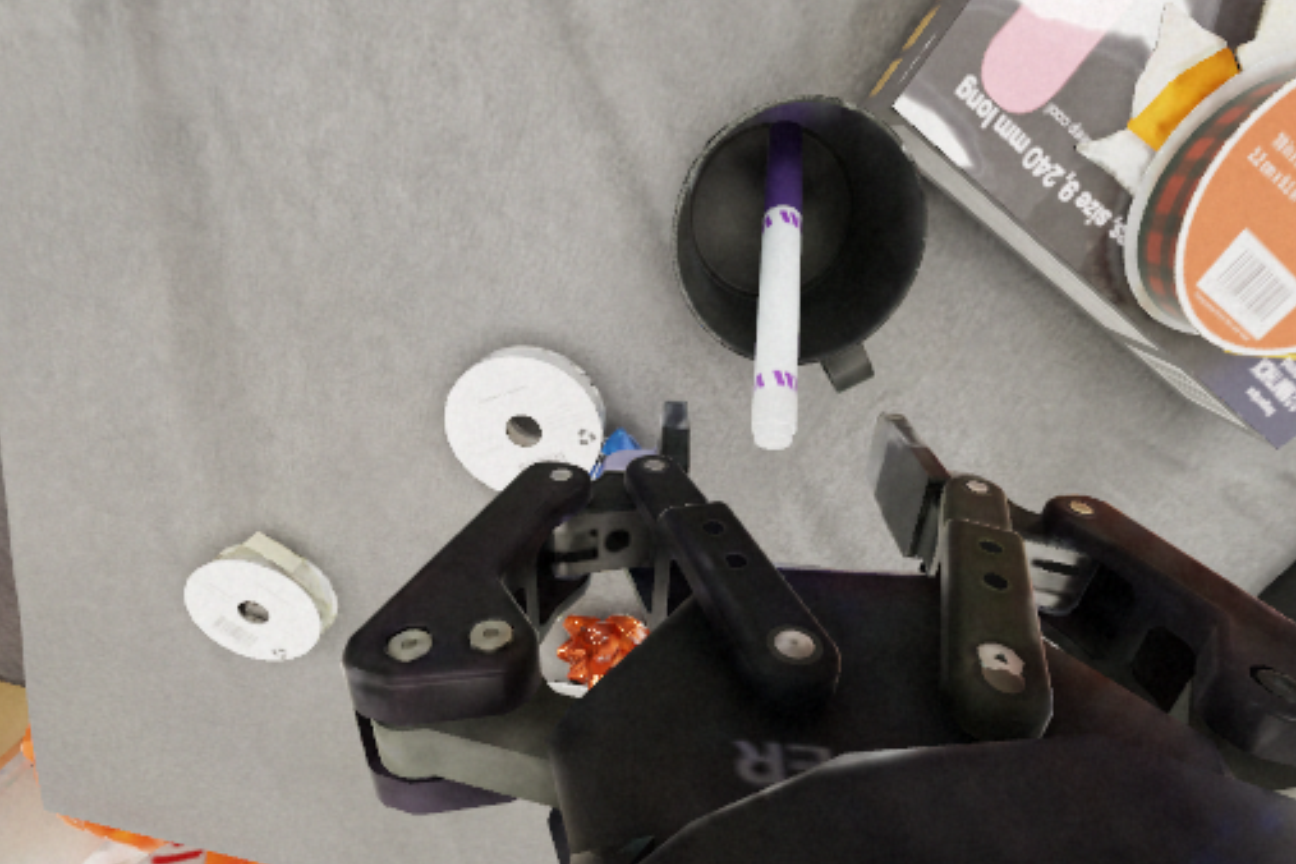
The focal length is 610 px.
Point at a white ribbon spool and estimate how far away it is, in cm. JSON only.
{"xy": [233, 596], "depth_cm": 38.0}
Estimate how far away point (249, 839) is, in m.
0.540
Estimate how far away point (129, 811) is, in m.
0.524
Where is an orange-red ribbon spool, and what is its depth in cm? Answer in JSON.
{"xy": [1287, 192], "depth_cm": 20.2}
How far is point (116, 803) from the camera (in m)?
0.519
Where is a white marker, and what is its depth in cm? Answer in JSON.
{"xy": [778, 228], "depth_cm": 22.0}
